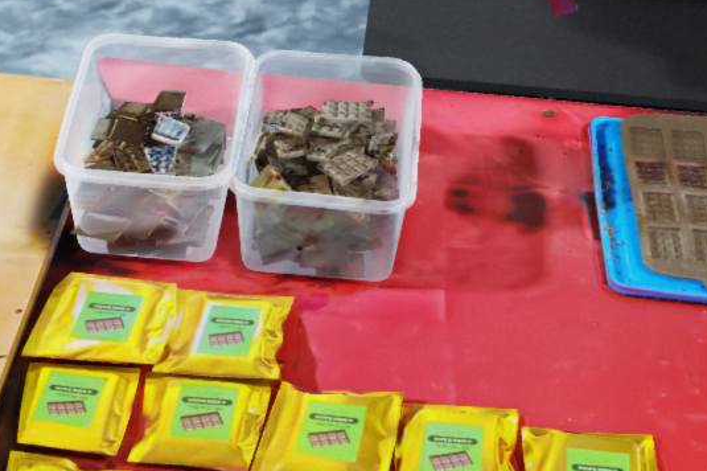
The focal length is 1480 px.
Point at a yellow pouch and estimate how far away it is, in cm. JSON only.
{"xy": [126, 338], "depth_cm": 101.8}
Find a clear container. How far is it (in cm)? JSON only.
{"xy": [165, 209], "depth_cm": 107.1}
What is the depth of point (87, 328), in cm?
102.3
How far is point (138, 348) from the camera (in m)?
1.013
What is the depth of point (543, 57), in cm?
143.5
